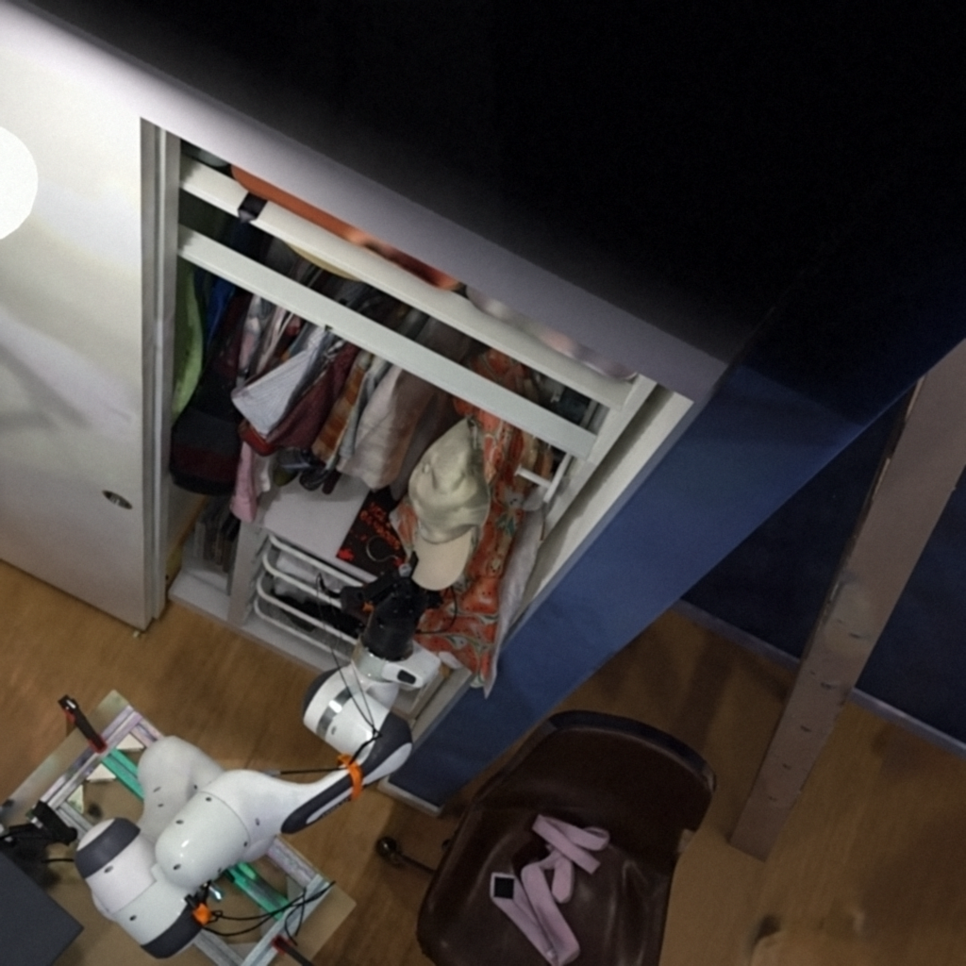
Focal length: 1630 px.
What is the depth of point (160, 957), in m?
2.33
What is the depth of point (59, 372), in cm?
266.2
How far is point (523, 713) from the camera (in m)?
2.91
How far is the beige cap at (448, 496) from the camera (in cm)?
242.9
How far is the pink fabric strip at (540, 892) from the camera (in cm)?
343.2
